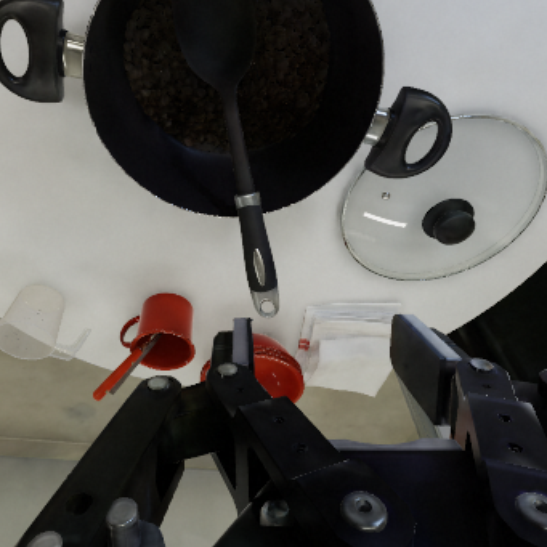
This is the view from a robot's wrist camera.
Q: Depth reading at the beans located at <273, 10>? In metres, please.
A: 0.383 meters.
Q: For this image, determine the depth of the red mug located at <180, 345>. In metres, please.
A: 0.652 meters.
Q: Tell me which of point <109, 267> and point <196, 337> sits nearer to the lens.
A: Point <109, 267>.
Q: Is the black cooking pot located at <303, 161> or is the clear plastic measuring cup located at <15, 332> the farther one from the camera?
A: The clear plastic measuring cup.
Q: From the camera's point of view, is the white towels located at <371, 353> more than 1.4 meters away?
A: Nope.
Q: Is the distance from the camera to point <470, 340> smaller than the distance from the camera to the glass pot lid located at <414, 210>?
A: Nope.
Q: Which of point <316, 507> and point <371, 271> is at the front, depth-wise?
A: Point <316, 507>.
